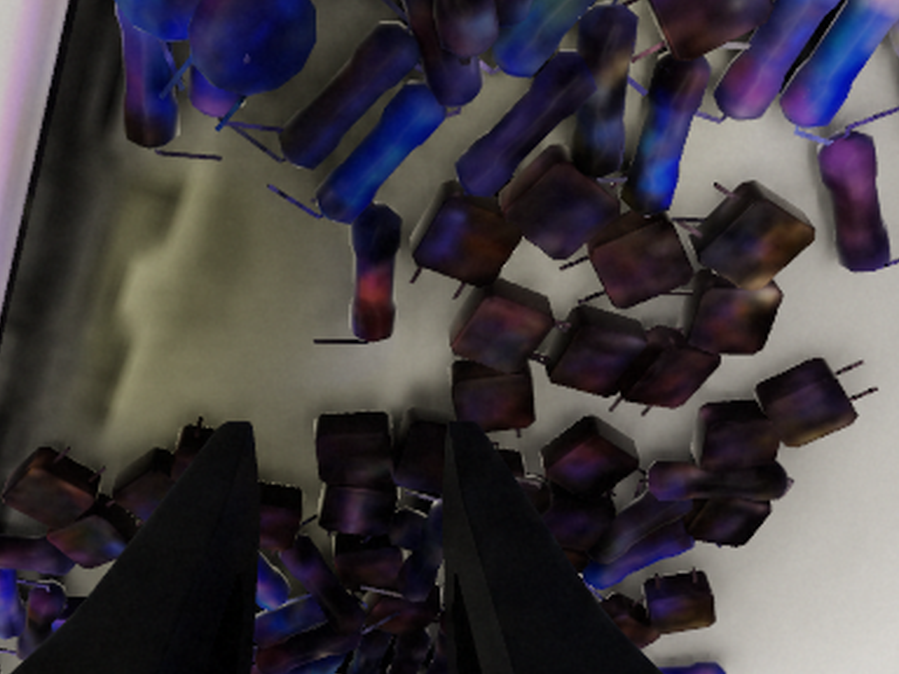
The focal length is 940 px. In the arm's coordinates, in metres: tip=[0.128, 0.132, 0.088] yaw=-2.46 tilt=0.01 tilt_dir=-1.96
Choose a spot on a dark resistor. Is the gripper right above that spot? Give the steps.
Dark resistor: pixel (378, 270)
Going straight down, the gripper lands at: (351, 345)
Gap right in the image ≈ 0.003 m
Gap up in the image ≈ 0.015 m
Image right, in the arm's axes = (cos(yaw), sin(yaw)) = (cos(-2.46), sin(-2.46)) = (-0.777, -0.630)
Image up, in the arm's axes = (-sin(yaw), cos(yaw)) = (0.630, -0.777)
Move = gap right × image right + gap up × image up = 0.003 × (-0.777, -0.630) + 0.015 × (0.630, -0.777) = (0.007, -0.014) m
New position = tip + move = (0.128, 0.132) + (0.007, -0.014) = (0.135, 0.118) m
Distance to move = √(0.007² + (-0.014)²) = 0.016 m
Lined up (within 0.02 m)? 0.016 < 0.02, so yes
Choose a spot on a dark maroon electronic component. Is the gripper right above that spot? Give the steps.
Dark maroon electronic component: pixel (523, 319)
Going straight down, the gripper lands at: (351, 345)
Gap right in the image ≈ 0.019 m
Gap up in the image ≈ 0.008 m
Image right, in the arm's axes = (cos(yaw), sin(yaw)) = (cos(-2.46), sin(-2.46)) = (-0.777, -0.630)
Image up, in the arm's axes = (-sin(yaw), cos(yaw)) = (0.630, -0.777)
Move = gap right × image right + gap up × image up = 0.019 × (-0.777, -0.630) + 0.008 × (0.630, -0.777) = (-0.010, -0.018) m
New position = tip + move = (0.128, 0.132) + (-0.010, -0.018) = (0.118, 0.114) m
Distance to move = √((-0.010)² + (-0.018)²) = 0.021 m
Lined up (within 0.02 m)? 0.021 ≥ 0.02, so no
